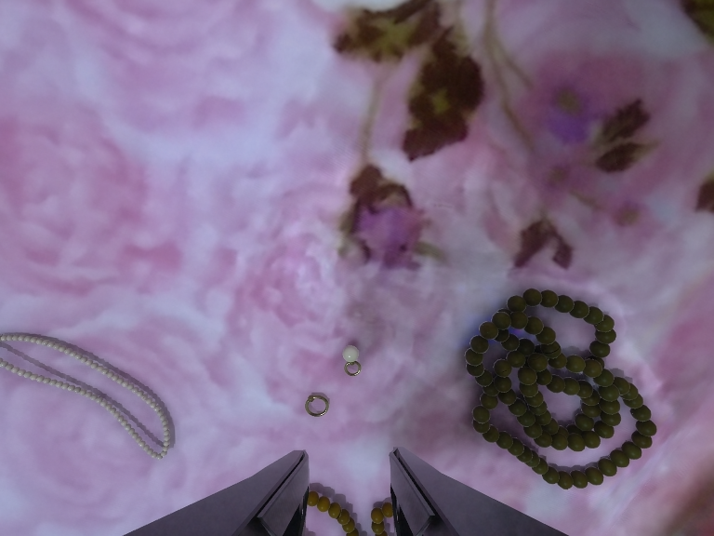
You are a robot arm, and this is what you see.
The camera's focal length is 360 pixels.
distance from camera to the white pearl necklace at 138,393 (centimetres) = 19
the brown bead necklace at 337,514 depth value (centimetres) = 20
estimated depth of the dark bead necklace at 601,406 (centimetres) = 18
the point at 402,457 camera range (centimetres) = 10
